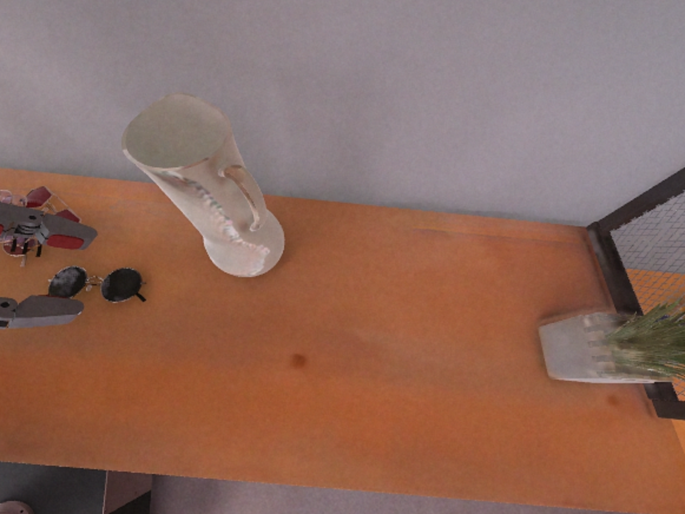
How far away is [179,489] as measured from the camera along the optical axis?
2.950ft

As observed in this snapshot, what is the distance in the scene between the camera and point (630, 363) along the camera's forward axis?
259 millimetres

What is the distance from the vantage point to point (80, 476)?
0.723 metres

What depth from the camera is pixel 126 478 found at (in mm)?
780

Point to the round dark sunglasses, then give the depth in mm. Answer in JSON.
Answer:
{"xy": [67, 285], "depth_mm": 366}

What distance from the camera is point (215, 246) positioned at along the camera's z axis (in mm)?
319

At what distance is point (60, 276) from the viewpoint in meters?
0.373

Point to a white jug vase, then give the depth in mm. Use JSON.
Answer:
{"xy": [189, 160], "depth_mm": 281}

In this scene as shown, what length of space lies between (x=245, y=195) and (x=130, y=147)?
0.094m

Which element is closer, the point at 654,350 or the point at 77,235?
the point at 654,350

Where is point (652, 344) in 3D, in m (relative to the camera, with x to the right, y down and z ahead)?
(0.304, 0.085, 0.238)

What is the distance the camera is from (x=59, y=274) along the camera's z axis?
1.233 ft

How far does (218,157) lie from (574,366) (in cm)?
44.2

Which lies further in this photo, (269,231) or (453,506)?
(453,506)

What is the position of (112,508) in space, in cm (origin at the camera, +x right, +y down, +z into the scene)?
(-62.1, 67.9, 71.6)

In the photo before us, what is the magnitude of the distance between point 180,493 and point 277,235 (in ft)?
3.598

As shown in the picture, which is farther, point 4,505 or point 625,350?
point 4,505

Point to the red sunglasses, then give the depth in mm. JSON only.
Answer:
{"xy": [34, 202], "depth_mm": 426}

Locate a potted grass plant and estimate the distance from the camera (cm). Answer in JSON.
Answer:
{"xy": [634, 347], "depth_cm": 25.5}

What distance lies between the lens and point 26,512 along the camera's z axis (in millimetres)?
682

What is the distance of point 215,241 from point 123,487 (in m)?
0.953
